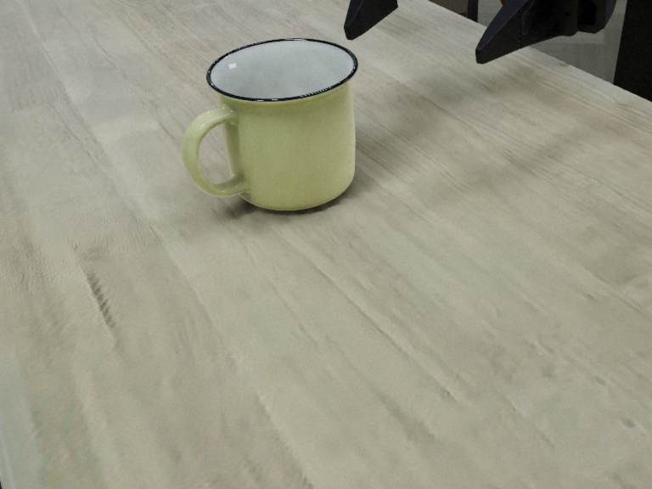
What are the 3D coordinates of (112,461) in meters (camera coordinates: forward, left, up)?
(0.334, 0.097, -0.099)

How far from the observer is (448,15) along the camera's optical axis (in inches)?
29.68

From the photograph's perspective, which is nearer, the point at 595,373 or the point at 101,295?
the point at 595,373

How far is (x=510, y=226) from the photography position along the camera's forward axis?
457 millimetres

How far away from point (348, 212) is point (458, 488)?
8.47 inches

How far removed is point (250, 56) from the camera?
1.626ft

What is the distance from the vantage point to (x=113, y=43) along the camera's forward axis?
2.477 ft

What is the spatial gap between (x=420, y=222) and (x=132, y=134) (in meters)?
0.261

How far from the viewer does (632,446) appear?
0.321 meters

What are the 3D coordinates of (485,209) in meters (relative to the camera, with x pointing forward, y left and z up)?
(0.473, -0.103, 0.023)

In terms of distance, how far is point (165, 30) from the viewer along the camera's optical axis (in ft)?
2.548

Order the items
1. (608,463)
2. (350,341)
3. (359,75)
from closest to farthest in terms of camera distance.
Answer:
(608,463) → (350,341) → (359,75)

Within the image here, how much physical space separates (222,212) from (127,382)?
0.153 m

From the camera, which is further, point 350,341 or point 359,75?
point 359,75

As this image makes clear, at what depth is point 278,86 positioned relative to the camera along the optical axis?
0.513m

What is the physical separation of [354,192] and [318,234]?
5.3 centimetres

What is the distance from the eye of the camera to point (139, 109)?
62.7 cm
